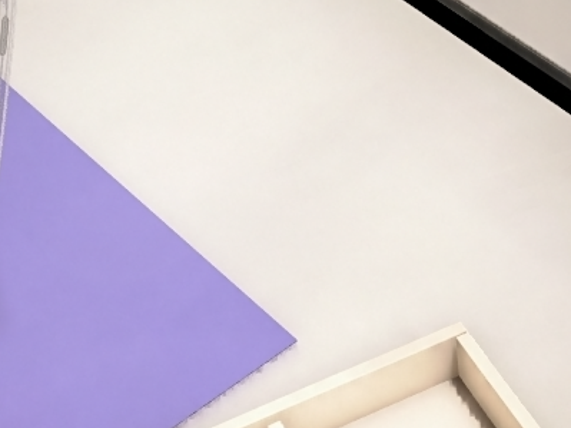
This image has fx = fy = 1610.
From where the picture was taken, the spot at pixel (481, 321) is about 70.4 centimeters away.
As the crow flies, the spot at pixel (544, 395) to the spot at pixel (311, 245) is 13.8 centimeters.
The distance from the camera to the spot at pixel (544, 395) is 67.1 centimeters.
